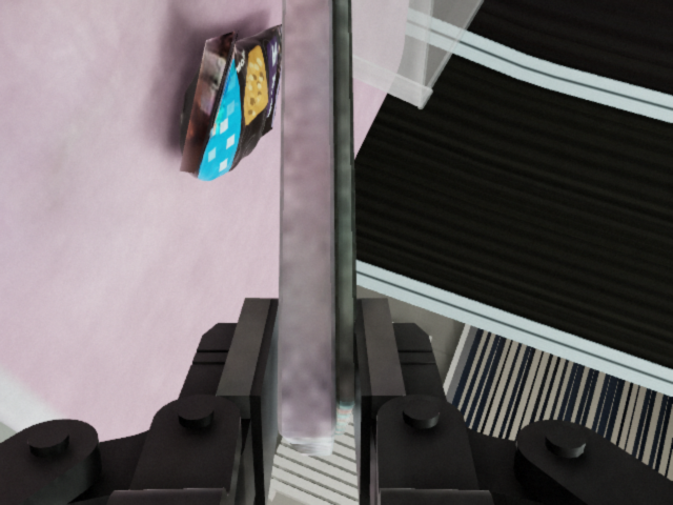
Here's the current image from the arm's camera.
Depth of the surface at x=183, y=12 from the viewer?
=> 0.452 m
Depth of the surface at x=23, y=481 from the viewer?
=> 0.089 m
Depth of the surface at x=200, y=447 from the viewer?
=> 0.095 m
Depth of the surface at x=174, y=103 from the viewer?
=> 0.478 m
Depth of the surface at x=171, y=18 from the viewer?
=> 0.442 m
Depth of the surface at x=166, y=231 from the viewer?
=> 0.529 m
